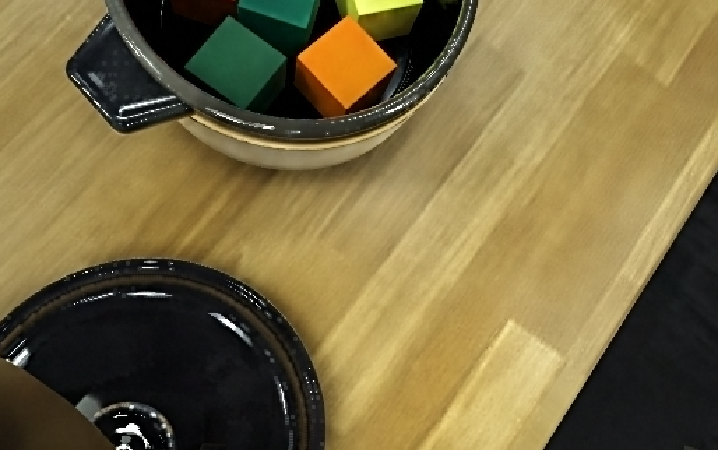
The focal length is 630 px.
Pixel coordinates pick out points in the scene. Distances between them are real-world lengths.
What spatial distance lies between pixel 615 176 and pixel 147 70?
0.193 meters

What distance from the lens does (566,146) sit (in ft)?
0.882

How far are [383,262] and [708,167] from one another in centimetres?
15.7

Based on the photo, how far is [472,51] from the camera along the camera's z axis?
270 mm

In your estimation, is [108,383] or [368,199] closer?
[108,383]

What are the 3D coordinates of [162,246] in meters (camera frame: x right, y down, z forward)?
(-0.073, 0.008, 0.236)

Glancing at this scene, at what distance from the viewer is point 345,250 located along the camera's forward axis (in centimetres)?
24.6

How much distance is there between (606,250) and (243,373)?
0.158m

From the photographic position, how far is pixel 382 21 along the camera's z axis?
24.1cm

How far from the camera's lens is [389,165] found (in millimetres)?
255

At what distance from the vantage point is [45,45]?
244 millimetres

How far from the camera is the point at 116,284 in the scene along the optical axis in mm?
214

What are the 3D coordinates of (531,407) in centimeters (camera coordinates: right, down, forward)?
(6.8, 7.2, 24.6)

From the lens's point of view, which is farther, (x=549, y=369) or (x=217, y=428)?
(x=549, y=369)

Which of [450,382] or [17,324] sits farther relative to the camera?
[450,382]

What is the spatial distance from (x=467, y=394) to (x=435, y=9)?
0.151 metres

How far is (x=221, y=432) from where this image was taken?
0.674 ft
